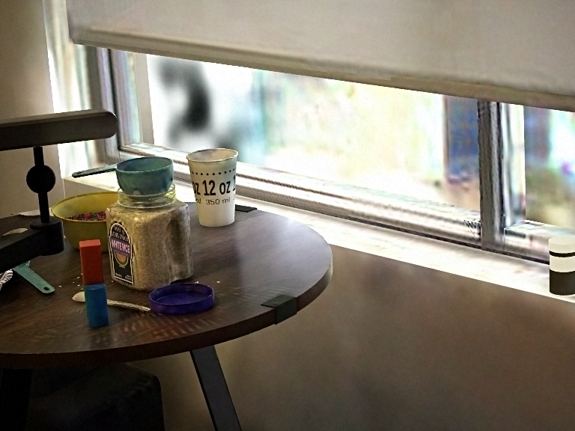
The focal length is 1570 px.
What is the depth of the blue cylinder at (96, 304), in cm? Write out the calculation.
Actual span ~ 6.3 cm
Endpoints: (95, 284), (99, 327)
Span in pixels = sqrt((99 - 95)**2 + (327 - 284)**2) = 43 px
Depth = focal length * actual span / span in pixels = 1570 * 6.3 / 43 = 230.0 cm
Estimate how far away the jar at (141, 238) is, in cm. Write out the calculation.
Actual span ~ 13.0 cm
Endpoints: (107, 241), (190, 234)
Span in pixels = sqrt((190 - 107)**2 + (241 - 234)**2) = 83 px
Depth = focal length * actual span / span in pixels = 1570 * 13.0 / 83 = 245.9 cm
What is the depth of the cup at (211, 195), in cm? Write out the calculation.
Actual span ~ 14.3 cm
Endpoints: (211, 149), (211, 226)
Span in pixels = 226 - 149 = 77 px
Depth = focal length * actual span / span in pixels = 1570 * 14.3 / 77 = 291.6 cm
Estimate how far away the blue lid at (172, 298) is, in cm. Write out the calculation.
Actual span ~ 9.6 cm
Endpoints: (149, 298), (213, 298)
Span in pixels = 213 - 149 = 64 px
Depth = focal length * actual span / span in pixels = 1570 * 9.6 / 64 = 235.5 cm
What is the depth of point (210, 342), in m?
2.252
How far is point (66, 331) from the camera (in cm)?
227.7
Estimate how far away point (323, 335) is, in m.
3.352
